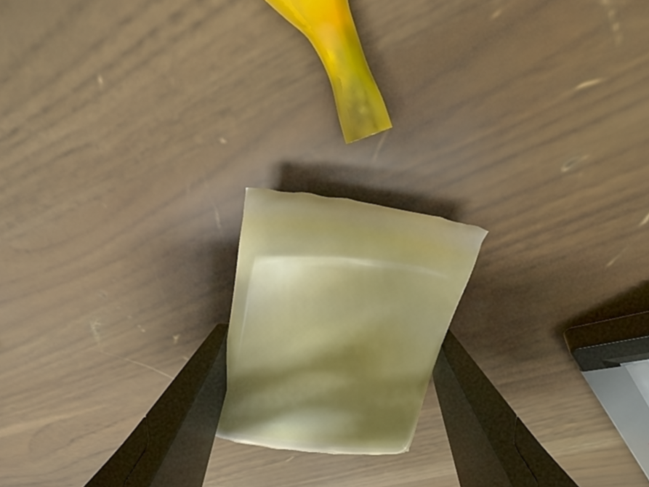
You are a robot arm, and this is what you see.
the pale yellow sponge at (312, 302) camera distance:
9.6 cm
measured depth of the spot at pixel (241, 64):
9.9 cm
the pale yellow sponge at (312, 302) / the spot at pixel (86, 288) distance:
11.3 cm
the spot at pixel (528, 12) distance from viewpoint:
8.6 cm
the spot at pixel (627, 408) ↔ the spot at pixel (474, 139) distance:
12.3 cm
